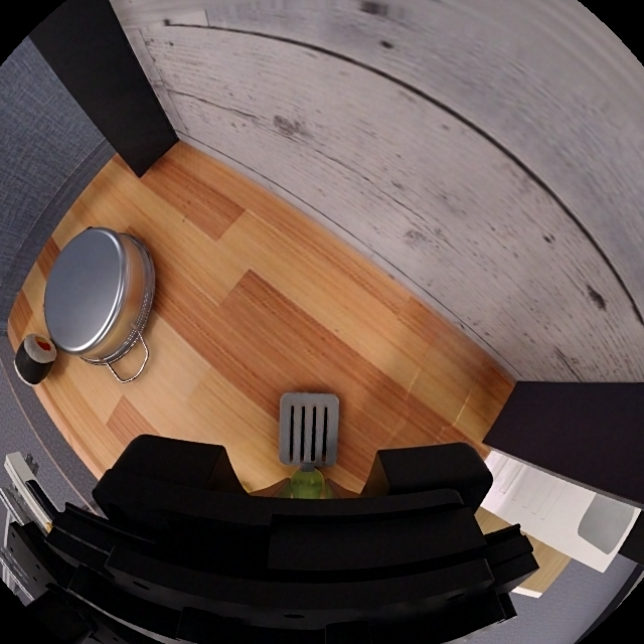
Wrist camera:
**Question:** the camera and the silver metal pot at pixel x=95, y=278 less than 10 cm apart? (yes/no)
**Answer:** No

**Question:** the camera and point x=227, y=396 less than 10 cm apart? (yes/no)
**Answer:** No

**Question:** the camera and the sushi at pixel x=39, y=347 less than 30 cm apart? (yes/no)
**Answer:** Yes

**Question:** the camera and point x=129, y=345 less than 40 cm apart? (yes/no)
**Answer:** Yes

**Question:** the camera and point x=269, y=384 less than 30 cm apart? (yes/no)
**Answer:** Yes

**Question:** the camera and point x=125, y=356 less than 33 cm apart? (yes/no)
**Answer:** Yes

